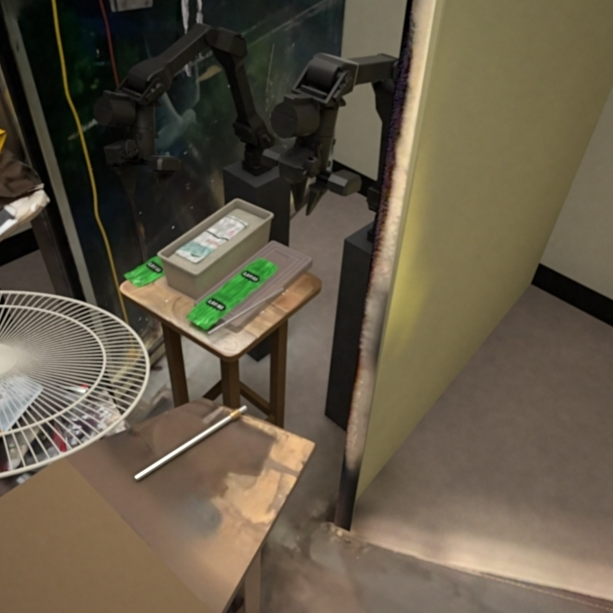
Let me know the depth of the crumpled white packaging at (27,206). Report lengths in cm.

About 123 cm

Tell me the distance from the viewpoint to point (408,336). Report lengths in cm.

About 139 cm

Distance from camera to the white printed packet at (222,230): does it exceed 300 cm? (Y/N)

N

distance from the white printed packet at (222,230) to the crumpled white packaging at (27,206) in cm?

About 41 cm

Camera-to-thin silver rod at (139,475) range in cm?

About 83 cm

For this image, determine the depth of point (496,68). Report lengths in cm.

About 104 cm

How far is the translucent plastic lid at (293,264) from me, looking through this camera in cm?

About 138 cm

Distance from the thin silver rod at (139,475) to point (265,205) in cm?

About 104 cm

